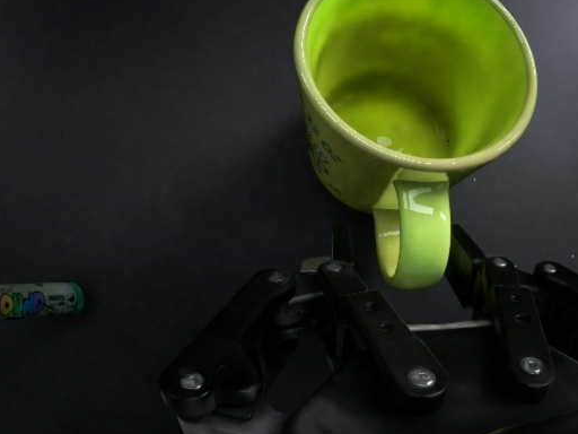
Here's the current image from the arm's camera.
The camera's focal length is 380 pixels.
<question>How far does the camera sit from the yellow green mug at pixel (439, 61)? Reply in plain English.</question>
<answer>Seen from the camera, the yellow green mug at pixel (439, 61) lies at a depth of 16.6 cm.</answer>
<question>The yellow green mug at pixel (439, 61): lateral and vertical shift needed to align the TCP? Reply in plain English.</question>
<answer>Getting the TCP in line with the yellow green mug at pixel (439, 61) takes 2.5 cm right and 8.3 cm up.</answer>
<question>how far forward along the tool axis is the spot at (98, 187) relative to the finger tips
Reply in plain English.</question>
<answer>The approach depth from the fingertips to the spot at (98, 187) is about 4.4 cm.</answer>
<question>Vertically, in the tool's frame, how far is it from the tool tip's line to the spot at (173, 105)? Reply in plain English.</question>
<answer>In the wrist camera image, the vertical offset of the spot at (173, 105) from the gripper's pointing line is 5.8 cm up.</answer>
